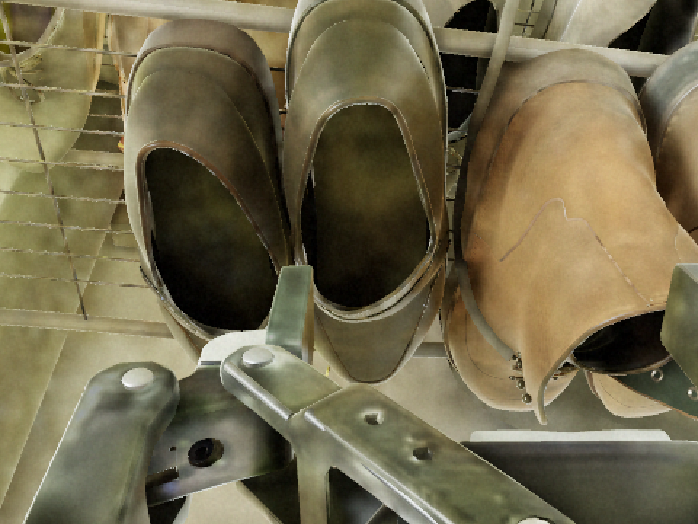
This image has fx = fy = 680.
### How far away from the viewer does the brown shoe located at (544, 137) sit?
It's 33.0 cm away.

### How far away from the viewer does the wire shoe rack located at (67, 322) sit?
It's 54.5 cm away.

### How far away from the viewer does point (323, 478) sit?
It's 9.5 cm away.

### How far away from the viewer does point (691, 336) sit?
It's 14.7 cm away.

### How far away from the viewer does point (93, 175) sit?
It's 88.1 cm away.

### How far away from the viewer does point (7, 115) sit?
It's 57.6 cm away.

